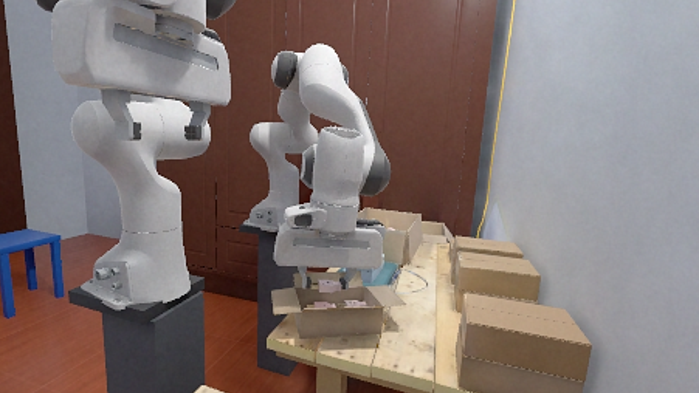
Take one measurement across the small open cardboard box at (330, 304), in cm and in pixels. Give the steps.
Physical size ~ 24.4 cm
Opposite edges: (272, 307), (402, 301)
Apparent size = sqrt((402 - 272)**2 + (307 - 301)**2) = 130 px
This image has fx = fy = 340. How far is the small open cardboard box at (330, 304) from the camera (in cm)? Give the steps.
Depth = focal length * physical size / apparent size = 340 * 24.4 / 130 = 63.8 cm
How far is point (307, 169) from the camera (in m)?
0.623
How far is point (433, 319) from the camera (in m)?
0.676
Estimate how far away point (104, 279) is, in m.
0.667
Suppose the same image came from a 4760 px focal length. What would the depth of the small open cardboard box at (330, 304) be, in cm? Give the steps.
Depth = focal length * physical size / apparent size = 4760 * 24.4 / 130 = 893.4 cm
